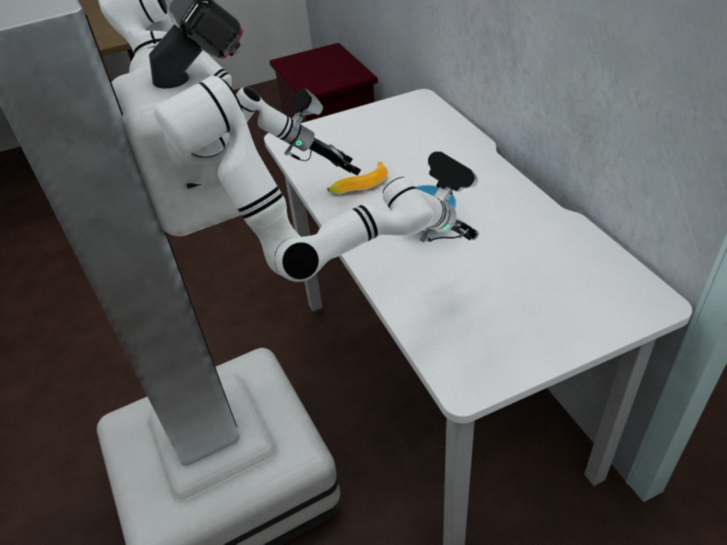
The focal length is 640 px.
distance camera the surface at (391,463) 1.97 m
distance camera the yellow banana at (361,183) 1.73 m
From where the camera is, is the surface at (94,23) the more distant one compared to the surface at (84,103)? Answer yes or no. Yes
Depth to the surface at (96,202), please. 1.10 m
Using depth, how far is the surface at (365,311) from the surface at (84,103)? 1.59 m
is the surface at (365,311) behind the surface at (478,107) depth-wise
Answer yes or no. Yes
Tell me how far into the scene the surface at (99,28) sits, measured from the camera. 2.84 m
